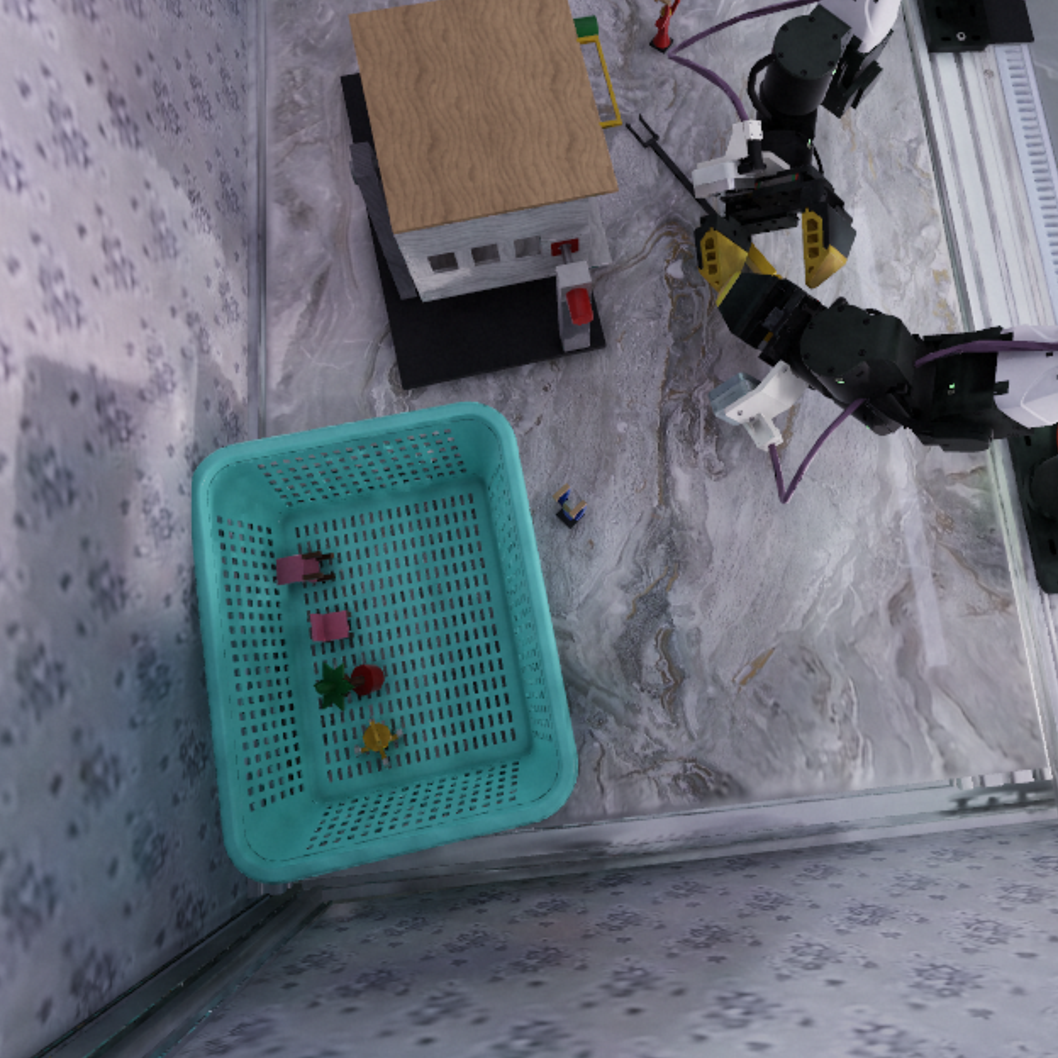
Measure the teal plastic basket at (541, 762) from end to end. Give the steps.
True size ≈ 34.4 cm
Edges: (329, 425), (410, 852)
Apparent size = sqrt((410 - 329)^2 + (852 - 425)^2) = 435 px
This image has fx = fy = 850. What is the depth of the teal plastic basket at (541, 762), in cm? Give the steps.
Depth = focal length * true size / apparent size = 850 * 34.4 / 435 = 67.2 cm
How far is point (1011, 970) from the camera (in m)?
0.480
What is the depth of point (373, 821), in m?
0.682
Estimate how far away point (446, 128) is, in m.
0.673
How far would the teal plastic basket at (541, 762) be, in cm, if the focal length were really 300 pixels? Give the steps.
Depth = focal length * true size / apparent size = 300 * 34.4 / 435 = 23.7 cm
